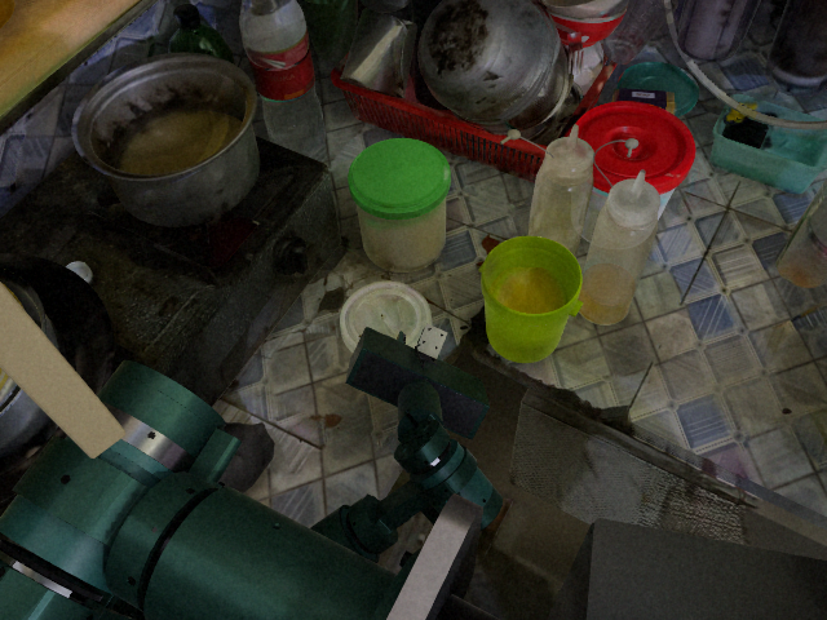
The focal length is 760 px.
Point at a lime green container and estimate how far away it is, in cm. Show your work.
Pixel: (531, 328)
Edge pixels: (525, 236), (541, 358)
Span in the image = √((541 - 525)² + (358 - 236)²) = 123 px
Physical span ≈ 16.2 cm
Distance = focal length · physical span / span in the image = 760 · 16.2 / 123 = 100.1 cm
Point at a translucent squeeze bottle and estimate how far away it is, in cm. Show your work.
Pixel: (618, 274)
Edge pixels: (585, 260), (640, 275)
Span in the image = √((640 - 585)² + (275 - 260)²) = 57 px
Physical span ≈ 7.1 cm
Distance = focal length · physical span / span in the image = 760 · 7.1 / 57 = 94.7 cm
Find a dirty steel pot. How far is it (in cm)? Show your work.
Pixel: (507, 51)
Edge pixels: (418, 63), (552, 63)
Span in the image = 552 - 418 = 134 px
Physical span ≈ 18.6 cm
Distance = focal length · physical span / span in the image = 760 · 18.6 / 134 = 105.5 cm
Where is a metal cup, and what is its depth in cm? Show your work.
Pixel: (372, 65)
Edge pixels: (371, 91), (394, 17)
Span in the image = √((394 - 371)² + (91 - 17)²) = 77 px
Physical span ≈ 11.2 cm
Distance = focal length · physical span / span in the image = 760 · 11.2 / 77 = 110.5 cm
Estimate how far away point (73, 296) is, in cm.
81.4
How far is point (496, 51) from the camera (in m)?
0.996
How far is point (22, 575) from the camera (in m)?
0.387
